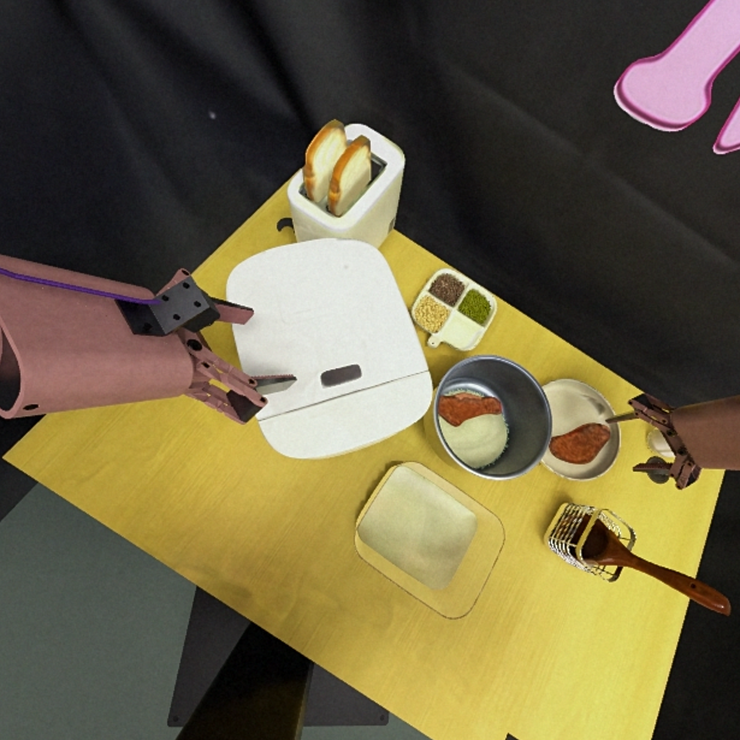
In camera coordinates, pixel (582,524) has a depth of 49.9 cm.
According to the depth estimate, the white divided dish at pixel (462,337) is 63.8 cm from the camera.
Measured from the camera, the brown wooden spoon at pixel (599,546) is 46.5 cm away.
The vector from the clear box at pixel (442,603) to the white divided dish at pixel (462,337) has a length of 48.9 cm.
